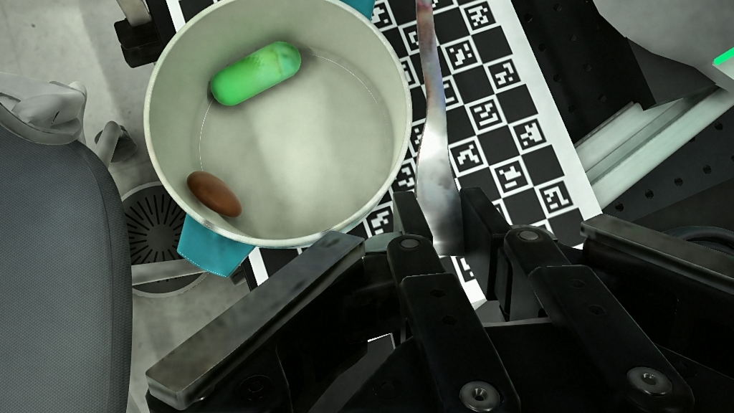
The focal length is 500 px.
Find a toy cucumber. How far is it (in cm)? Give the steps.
Position in the image: (239, 87)
Edge pixels: (213, 94), (298, 50)
Span in the image = sqrt((298 - 213)^2 + (94 - 50)^2) = 96 px
Physical span: about 5.3 cm
Distance from the camera = focal length * physical span / span in the image = 500 * 5.3 / 96 = 27.6 cm
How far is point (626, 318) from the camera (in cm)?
8.9
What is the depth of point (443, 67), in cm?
30.5
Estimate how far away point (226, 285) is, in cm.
108.1
